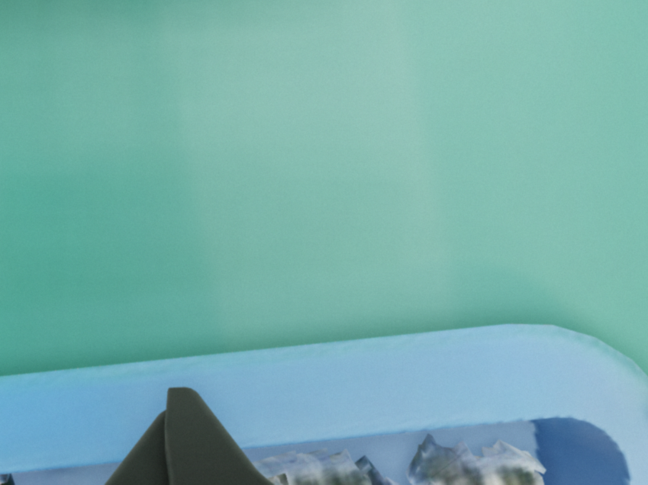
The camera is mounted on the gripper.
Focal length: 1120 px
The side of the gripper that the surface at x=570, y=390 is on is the right.
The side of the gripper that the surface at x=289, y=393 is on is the right.
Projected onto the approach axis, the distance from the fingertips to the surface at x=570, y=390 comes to 12 millimeters.
